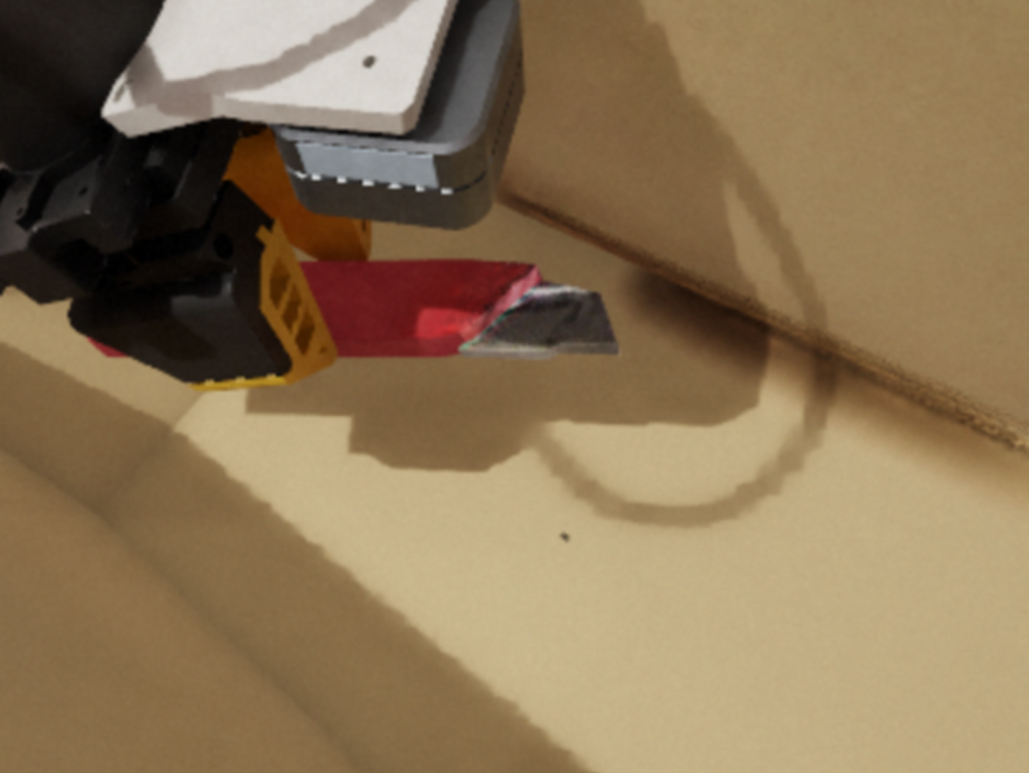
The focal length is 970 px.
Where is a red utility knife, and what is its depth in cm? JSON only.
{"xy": [425, 293], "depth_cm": 27.5}
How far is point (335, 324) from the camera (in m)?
0.282
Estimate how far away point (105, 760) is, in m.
0.165
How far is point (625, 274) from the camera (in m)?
0.348
